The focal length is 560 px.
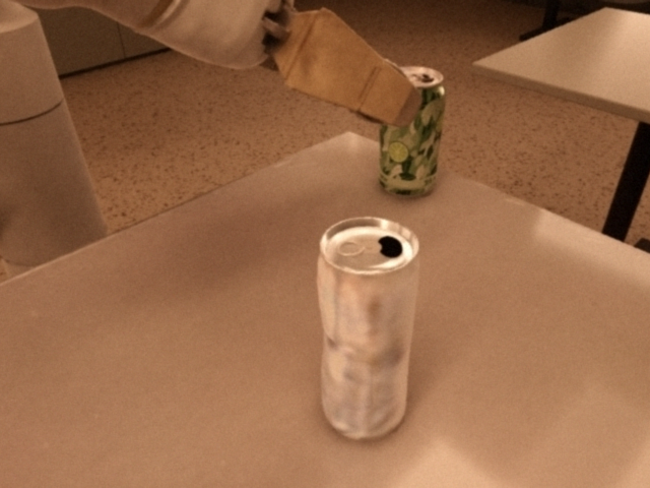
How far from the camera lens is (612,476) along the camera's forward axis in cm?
33.0

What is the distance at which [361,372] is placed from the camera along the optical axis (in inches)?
12.35

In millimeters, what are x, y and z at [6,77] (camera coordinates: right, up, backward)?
(-376, 196, -661)

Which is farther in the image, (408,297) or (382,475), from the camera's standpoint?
(382,475)

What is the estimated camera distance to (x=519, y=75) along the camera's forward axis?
1.228 metres

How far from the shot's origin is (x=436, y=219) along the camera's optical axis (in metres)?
0.551

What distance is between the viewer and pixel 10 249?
2.595 feet

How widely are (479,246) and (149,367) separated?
0.993 ft

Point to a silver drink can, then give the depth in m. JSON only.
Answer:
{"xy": [359, 324], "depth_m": 0.291}

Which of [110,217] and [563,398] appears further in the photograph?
[110,217]

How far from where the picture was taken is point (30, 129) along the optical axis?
705mm

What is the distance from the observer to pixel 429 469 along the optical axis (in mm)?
335

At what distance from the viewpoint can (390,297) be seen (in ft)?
0.927

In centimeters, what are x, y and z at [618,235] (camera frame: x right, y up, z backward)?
(76.1, 2.2, -145.6)

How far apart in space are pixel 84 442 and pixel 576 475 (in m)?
0.301

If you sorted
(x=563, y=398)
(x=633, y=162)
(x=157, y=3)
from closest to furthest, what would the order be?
(x=157, y=3) → (x=563, y=398) → (x=633, y=162)

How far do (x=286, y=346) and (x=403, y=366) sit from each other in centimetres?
12.0

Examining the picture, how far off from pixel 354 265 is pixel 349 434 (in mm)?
126
